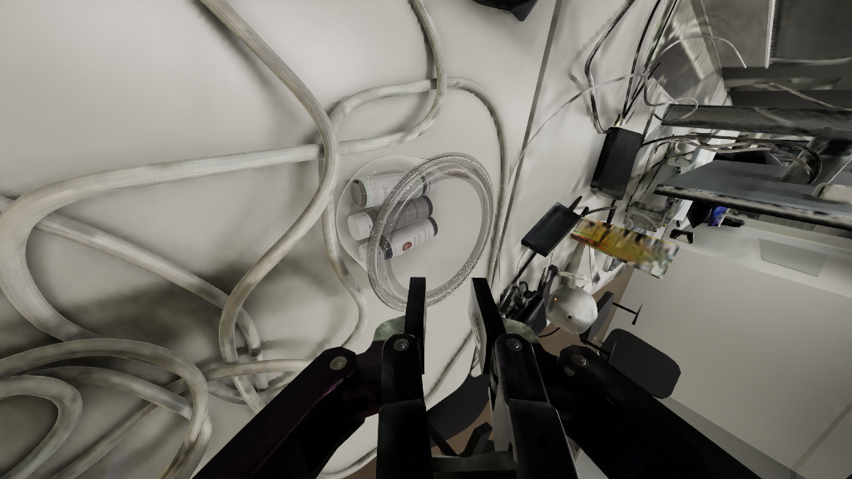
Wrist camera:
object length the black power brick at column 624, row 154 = 0.143 metres
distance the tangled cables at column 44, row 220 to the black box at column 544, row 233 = 0.492 metres
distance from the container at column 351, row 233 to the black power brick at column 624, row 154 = 0.590 metres
